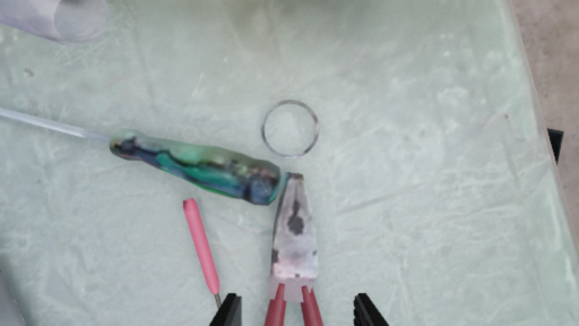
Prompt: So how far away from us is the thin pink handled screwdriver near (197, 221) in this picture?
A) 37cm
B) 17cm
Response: B) 17cm

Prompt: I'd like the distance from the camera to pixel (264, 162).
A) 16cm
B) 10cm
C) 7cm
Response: A) 16cm

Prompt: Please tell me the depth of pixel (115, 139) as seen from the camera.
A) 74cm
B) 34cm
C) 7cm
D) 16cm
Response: D) 16cm

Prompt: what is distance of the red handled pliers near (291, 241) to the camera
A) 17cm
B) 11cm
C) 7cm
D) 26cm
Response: A) 17cm

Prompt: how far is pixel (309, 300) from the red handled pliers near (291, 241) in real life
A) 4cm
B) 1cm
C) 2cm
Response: A) 4cm

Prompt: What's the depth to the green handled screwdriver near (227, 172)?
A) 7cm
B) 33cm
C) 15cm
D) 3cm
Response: C) 15cm

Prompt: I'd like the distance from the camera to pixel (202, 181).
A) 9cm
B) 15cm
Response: B) 15cm

